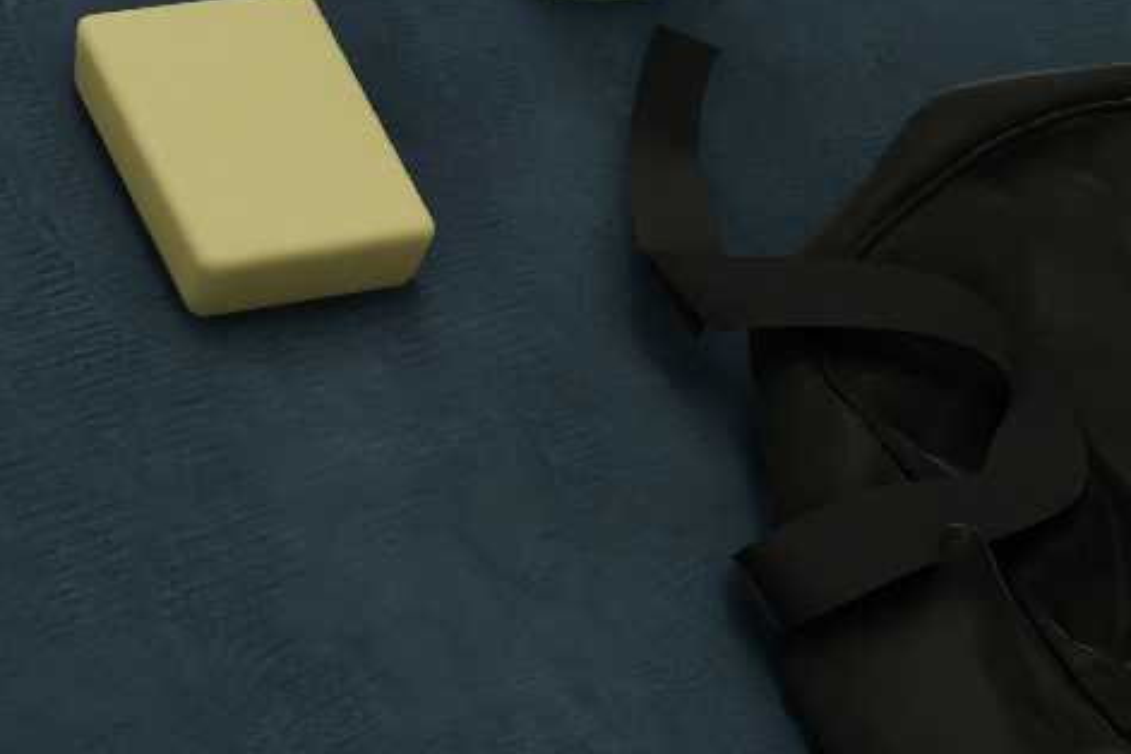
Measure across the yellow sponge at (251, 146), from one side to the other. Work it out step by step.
Real size ≈ 7.6 cm
Opposite edges: (136, 205), (362, 91)
Size in pixels = √((362 − 136)² + (205 − 91)²) = 253 px
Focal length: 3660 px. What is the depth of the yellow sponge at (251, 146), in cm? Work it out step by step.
Depth = focal length × real size / size in pixels = 3660 × 7.6 / 253 = 109.9 cm
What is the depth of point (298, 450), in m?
1.001
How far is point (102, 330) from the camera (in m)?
1.018
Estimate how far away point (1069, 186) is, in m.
1.088
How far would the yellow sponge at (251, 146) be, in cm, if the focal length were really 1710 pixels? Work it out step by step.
Depth = focal length × real size / size in pixels = 1710 × 7.6 / 253 = 51.4 cm
